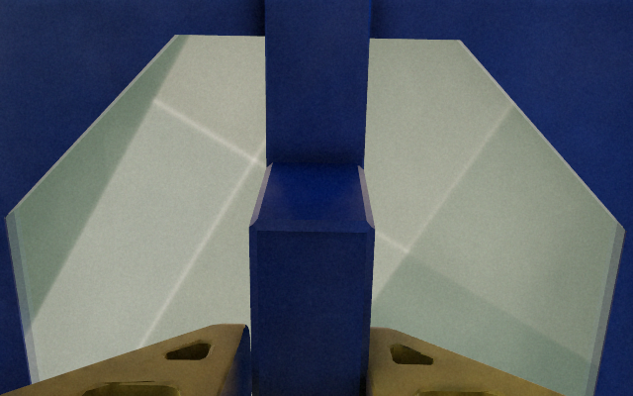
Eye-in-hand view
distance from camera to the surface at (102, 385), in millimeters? Maybe 71 mm.
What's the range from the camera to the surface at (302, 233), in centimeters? Around 7.0 cm.
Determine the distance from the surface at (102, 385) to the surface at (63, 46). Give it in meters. I get 0.048 m.
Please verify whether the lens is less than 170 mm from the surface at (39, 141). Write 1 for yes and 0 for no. 1
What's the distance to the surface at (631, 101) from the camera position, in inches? That's 3.6 in.
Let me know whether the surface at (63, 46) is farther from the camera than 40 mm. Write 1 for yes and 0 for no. 1
